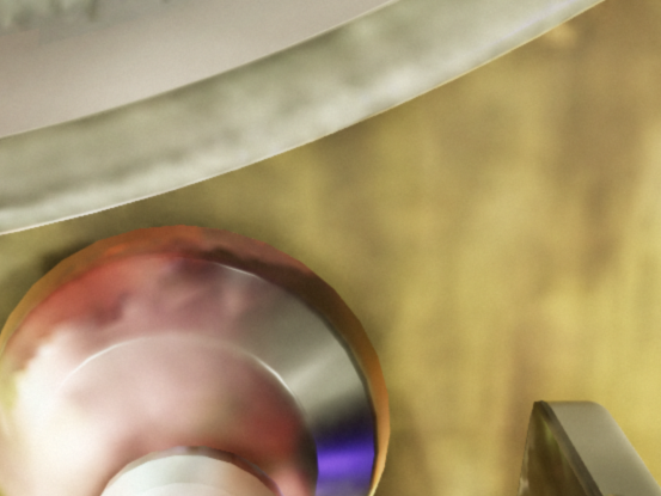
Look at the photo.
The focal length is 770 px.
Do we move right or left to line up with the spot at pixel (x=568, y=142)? right
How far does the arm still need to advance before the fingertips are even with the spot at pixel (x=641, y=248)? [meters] 0.016
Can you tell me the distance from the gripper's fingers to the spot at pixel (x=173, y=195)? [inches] 1.2
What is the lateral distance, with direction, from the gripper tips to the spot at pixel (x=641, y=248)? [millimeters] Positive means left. -50
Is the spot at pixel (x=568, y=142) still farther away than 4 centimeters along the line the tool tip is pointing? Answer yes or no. no
